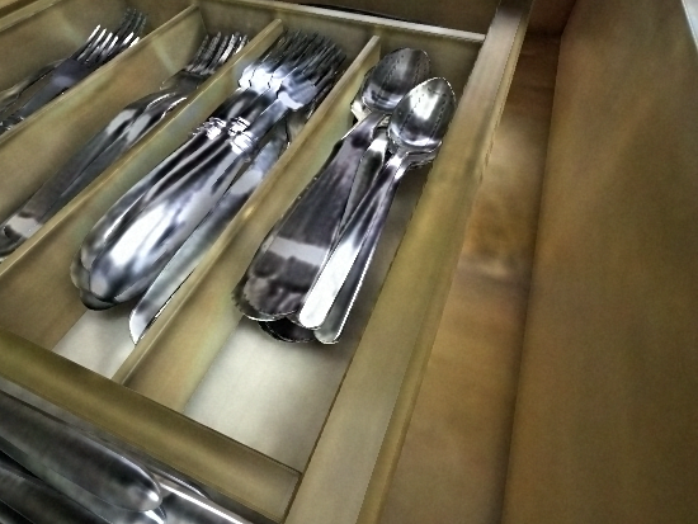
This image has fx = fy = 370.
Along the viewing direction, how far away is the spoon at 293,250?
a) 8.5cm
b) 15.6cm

b)

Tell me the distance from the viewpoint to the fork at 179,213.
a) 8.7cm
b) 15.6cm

b)

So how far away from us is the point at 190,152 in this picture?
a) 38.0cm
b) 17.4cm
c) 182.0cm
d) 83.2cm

b)

